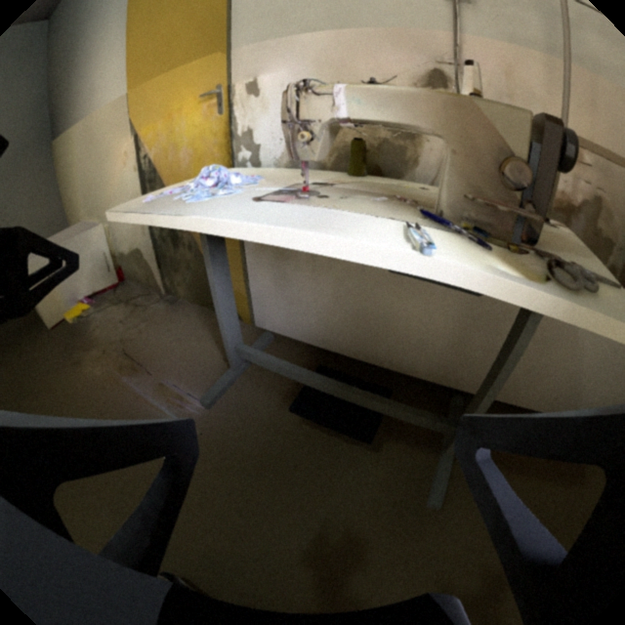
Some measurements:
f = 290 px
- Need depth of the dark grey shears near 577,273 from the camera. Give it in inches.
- 11.0in
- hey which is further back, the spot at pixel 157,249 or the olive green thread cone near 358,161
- the spot at pixel 157,249
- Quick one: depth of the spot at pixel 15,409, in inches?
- 33.8in
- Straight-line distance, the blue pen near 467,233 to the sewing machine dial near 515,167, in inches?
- 5.1in
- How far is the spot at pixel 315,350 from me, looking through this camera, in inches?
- 51.6in
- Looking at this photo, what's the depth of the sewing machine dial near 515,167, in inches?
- 11.9in
